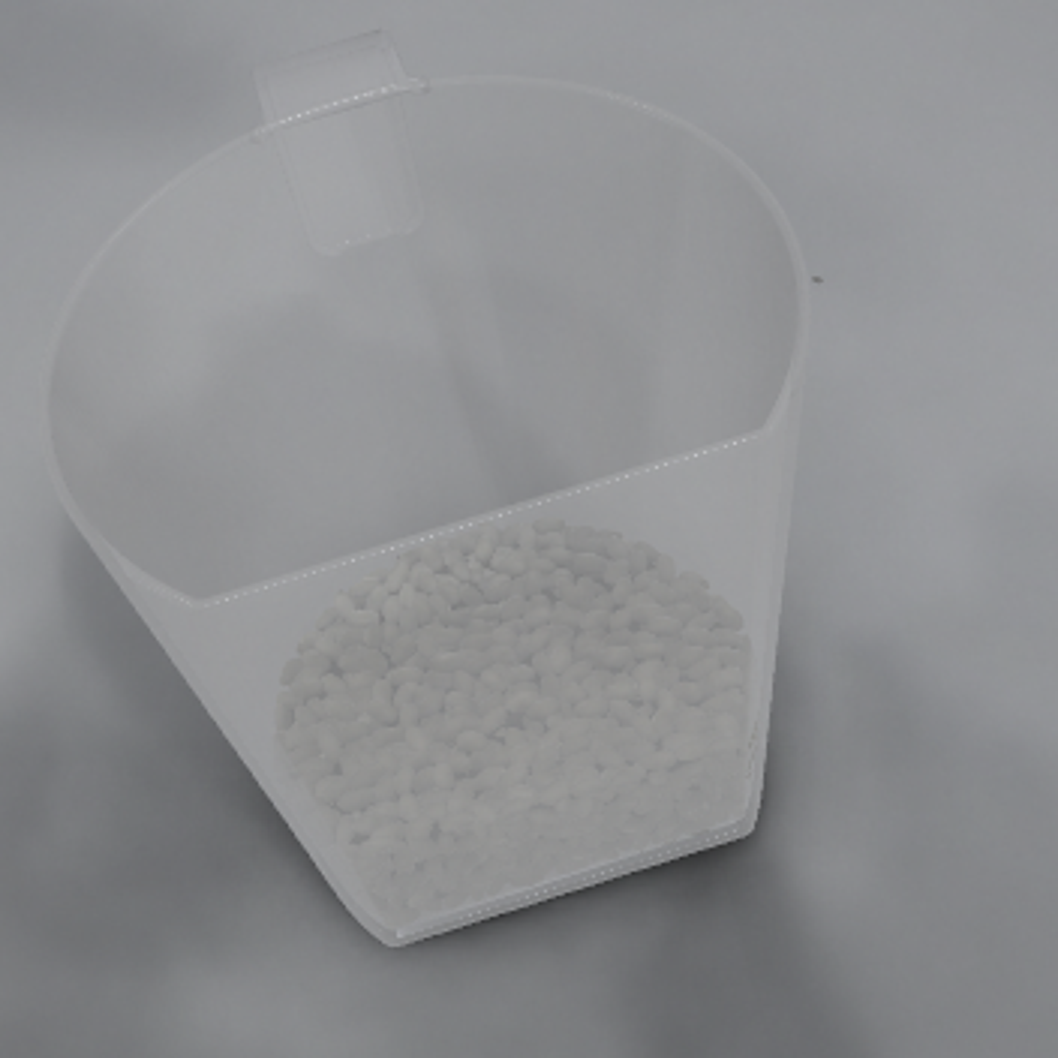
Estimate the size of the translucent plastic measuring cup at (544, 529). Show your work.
Actual size ≈ 9.7 cm
Edges: (257, 123), (754, 826)
Size in pixels = √((754 - 257)² + (826 - 123)²) = 861 px
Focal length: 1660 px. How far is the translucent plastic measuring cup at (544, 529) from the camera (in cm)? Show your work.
Distance = focal length · actual size / size in pixels = 1660 · 9.7 / 861 = 18.7 cm
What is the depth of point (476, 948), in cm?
20.2
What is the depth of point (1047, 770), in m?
0.205
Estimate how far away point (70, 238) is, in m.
0.293
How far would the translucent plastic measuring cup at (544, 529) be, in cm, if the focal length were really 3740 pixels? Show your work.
Distance = focal length · actual size / size in pixels = 3740 · 9.7 / 861 = 42.1 cm
